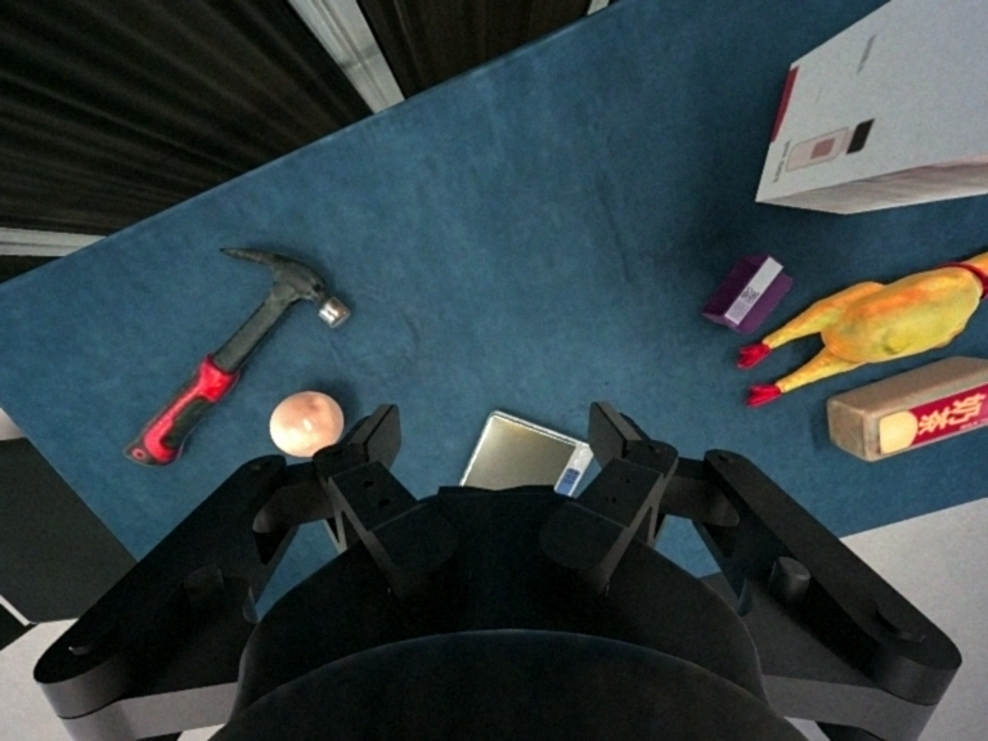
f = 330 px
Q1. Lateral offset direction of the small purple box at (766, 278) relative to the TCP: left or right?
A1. Right, I think.

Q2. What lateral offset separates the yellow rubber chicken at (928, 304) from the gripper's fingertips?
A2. 35 centimetres right, roughly.

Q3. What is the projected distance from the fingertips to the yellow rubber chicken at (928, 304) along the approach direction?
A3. Looks like 13 centimetres.

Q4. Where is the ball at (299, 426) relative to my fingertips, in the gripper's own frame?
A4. Move the gripper 17 centimetres left, 7 centimetres down and 12 centimetres forward.

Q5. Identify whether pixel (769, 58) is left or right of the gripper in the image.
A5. Going by the photo, right.

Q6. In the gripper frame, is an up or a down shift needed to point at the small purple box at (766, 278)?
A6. In the tool frame, pointing straight at the small purple box at (766, 278) requires the gripper to move up.

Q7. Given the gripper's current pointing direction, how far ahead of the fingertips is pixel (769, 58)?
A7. It's 18 centimetres.

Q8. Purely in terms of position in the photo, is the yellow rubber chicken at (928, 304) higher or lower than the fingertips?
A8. In the photo, the yellow rubber chicken at (928, 304) appears higher than the fingertips.

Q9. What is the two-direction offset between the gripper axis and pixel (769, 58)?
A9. To center pixel (769, 58) on the tool axis, the gripper moves 22 centimetres right and 23 centimetres up.

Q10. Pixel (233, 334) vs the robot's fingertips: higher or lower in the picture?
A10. In the picture, pixel (233, 334) appears higher than the robot's fingertips.

